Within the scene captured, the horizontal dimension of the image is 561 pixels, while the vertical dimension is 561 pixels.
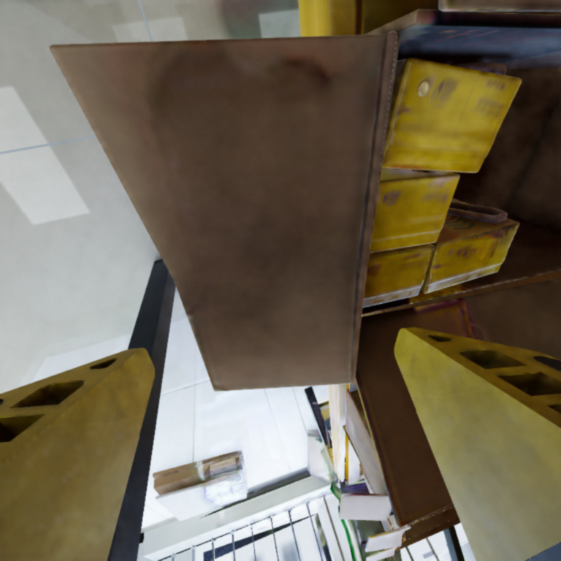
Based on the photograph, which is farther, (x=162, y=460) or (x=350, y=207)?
(x=162, y=460)

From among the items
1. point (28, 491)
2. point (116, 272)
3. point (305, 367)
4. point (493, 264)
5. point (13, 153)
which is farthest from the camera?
point (116, 272)

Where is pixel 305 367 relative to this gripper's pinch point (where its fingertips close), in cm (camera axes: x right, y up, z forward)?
(1.5, -1.9, 3.5)

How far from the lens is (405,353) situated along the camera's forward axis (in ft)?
0.30

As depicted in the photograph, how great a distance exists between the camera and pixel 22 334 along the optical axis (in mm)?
648

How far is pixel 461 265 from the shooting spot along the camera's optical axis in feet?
0.57

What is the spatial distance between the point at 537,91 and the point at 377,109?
280 mm

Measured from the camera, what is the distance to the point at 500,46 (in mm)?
99

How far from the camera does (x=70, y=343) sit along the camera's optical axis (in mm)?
698

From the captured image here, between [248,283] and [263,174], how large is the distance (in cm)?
4.2

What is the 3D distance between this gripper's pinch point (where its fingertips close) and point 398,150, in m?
0.11

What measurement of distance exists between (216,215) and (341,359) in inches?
3.66

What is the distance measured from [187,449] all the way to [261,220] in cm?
139.7

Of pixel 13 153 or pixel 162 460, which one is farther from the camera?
pixel 162 460

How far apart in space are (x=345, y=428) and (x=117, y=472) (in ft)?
1.83

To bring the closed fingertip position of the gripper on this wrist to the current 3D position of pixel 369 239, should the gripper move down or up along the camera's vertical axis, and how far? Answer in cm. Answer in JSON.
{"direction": "up", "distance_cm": 4.2}

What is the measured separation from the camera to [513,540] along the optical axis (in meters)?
0.06

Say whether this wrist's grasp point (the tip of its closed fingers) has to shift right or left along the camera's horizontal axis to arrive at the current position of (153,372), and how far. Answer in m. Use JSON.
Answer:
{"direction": "left", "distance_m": 0.046}

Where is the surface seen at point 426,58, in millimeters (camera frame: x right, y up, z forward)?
(71, 107, 122)

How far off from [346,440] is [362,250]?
2.156 feet

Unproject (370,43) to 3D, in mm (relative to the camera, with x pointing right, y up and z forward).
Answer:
(25, 66, 71)

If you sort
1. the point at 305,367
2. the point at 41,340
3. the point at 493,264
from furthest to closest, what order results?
the point at 41,340 → the point at 493,264 → the point at 305,367

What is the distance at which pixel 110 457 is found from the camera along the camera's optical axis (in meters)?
0.07

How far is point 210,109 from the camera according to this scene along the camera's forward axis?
68 millimetres

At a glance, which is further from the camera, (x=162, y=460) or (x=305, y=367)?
(x=162, y=460)

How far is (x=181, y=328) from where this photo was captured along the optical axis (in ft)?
2.51

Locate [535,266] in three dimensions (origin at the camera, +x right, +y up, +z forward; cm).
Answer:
(21.1, 1.1, 21.0)
